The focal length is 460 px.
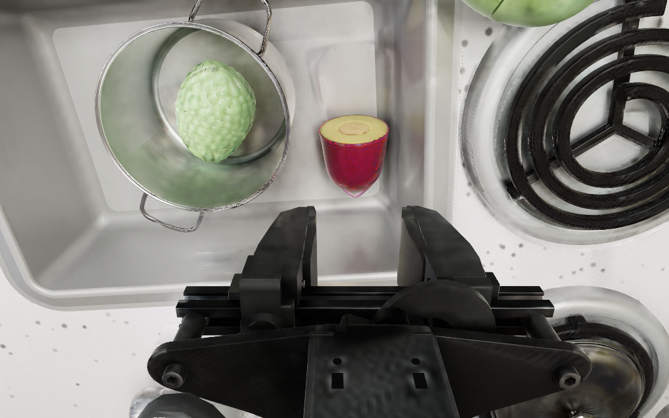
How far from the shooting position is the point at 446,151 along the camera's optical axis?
0.741 ft

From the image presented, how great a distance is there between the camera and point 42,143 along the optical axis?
0.268m

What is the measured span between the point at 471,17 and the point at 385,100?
0.085 m

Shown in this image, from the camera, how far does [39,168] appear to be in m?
0.265

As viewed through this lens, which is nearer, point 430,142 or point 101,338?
point 430,142

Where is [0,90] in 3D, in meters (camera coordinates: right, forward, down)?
(-0.176, 0.240, -0.062)

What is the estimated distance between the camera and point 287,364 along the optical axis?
0.345 ft

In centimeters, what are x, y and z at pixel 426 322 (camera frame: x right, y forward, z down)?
(2.5, 12.4, 3.1)

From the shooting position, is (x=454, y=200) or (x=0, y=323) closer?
(x=454, y=200)

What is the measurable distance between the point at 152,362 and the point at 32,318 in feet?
0.728

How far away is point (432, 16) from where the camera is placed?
0.197 metres

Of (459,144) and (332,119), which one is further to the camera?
(332,119)

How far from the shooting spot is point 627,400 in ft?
0.876

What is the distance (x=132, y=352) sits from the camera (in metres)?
0.286

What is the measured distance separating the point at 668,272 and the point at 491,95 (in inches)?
6.21

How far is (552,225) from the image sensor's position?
231 mm

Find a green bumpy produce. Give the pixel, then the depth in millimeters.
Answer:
(221, 95), 234 millimeters

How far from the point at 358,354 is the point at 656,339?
0.826 ft
